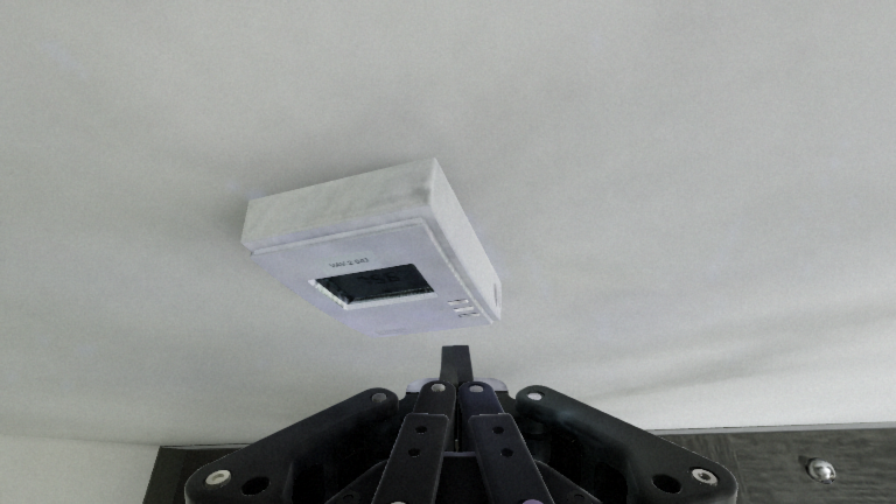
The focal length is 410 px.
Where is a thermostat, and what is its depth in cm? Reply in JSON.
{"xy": [412, 260], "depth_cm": 16.3}
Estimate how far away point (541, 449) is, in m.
0.127
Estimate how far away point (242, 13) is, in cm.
10.1
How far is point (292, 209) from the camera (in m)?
0.158
